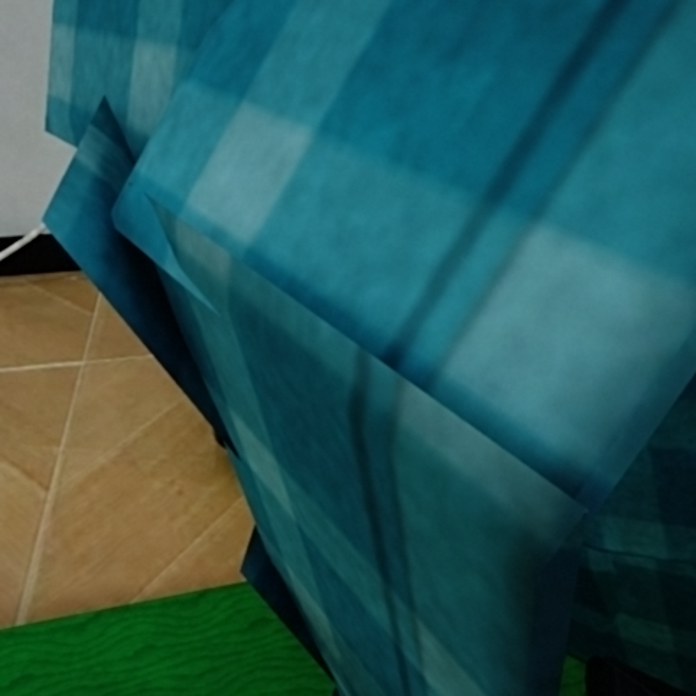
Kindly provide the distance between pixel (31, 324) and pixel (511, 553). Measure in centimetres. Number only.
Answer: 82.4
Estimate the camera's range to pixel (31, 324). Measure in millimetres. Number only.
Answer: 749
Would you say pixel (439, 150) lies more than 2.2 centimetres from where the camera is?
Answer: yes
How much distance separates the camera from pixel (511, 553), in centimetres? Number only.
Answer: 3.8
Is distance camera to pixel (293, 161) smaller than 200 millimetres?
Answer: yes
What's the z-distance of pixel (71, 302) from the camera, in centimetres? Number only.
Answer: 79.5
